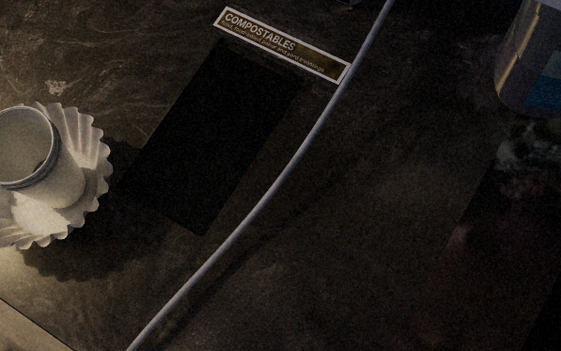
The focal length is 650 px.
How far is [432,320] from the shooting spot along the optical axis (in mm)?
681

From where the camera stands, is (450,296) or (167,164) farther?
(167,164)

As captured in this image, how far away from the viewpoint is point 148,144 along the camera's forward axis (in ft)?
2.591

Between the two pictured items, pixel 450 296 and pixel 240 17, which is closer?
pixel 450 296

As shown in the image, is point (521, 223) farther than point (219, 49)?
No

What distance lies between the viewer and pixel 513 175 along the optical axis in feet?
2.393

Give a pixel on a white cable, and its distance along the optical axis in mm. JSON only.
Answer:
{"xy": [256, 210], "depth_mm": 705}

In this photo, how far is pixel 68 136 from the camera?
2.526 feet

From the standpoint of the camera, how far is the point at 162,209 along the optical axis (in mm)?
1167

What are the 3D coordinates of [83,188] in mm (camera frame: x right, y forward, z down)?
(-235, 759, 16)

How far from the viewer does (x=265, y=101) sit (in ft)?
3.804

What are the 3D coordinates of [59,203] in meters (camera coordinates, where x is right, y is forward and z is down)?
(-0.256, 0.737, 0.033)

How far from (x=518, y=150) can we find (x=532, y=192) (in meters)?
0.051

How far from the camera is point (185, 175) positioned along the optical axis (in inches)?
46.82

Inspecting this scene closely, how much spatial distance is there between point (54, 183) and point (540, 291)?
1.723 feet

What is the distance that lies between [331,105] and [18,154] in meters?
0.357

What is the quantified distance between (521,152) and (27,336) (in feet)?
4.179

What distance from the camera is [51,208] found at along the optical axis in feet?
2.493
